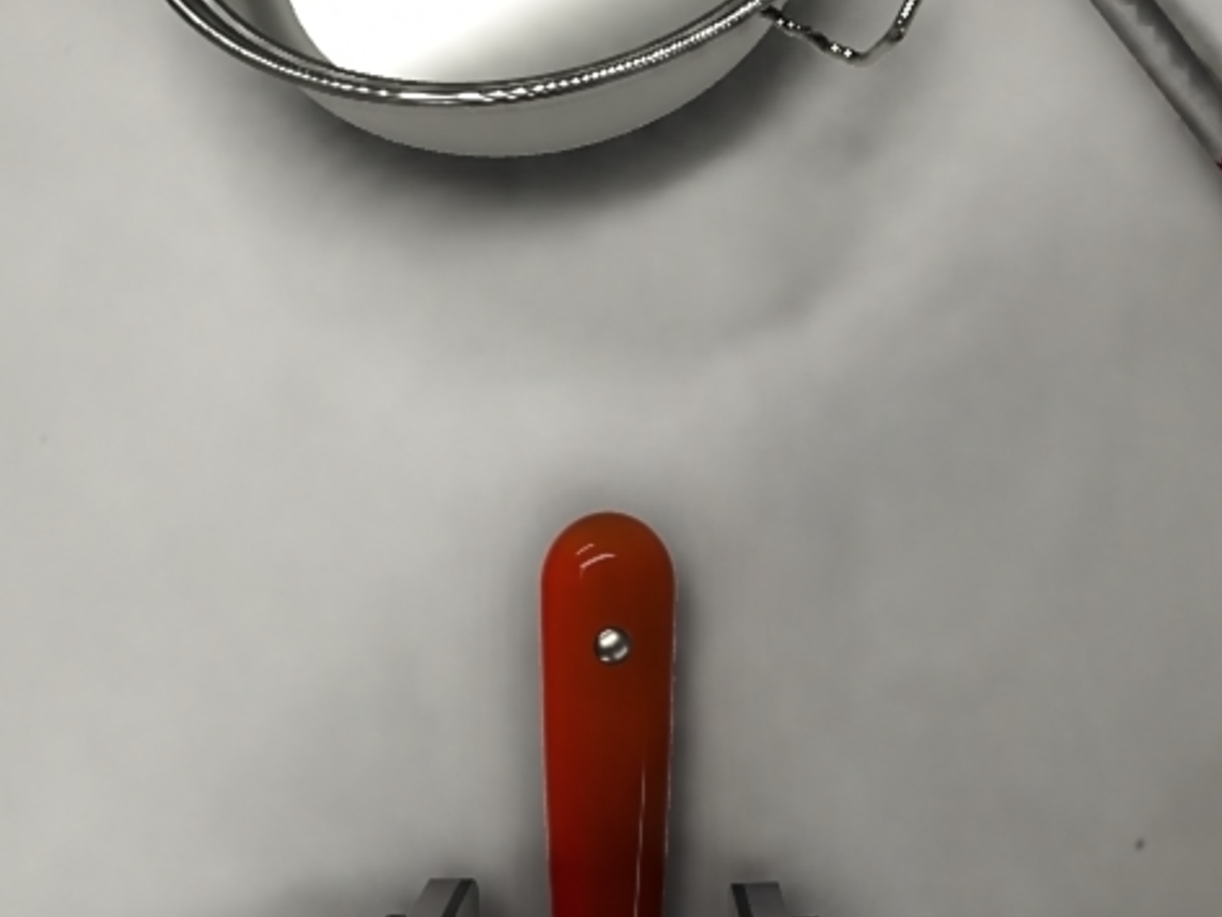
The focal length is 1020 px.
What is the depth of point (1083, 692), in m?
0.14
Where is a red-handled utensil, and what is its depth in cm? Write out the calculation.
Position in the image: (609, 589)
Edges: (546, 856), (664, 856)
Size in pixels = 664 - 546 = 118 px
Actual size ≈ 1.6 cm
Distance from the camera = focal length × actual size / size in pixels = 1020 × 1.6 / 118 = 13.8 cm
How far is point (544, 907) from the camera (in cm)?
13.9
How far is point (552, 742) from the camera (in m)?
0.13
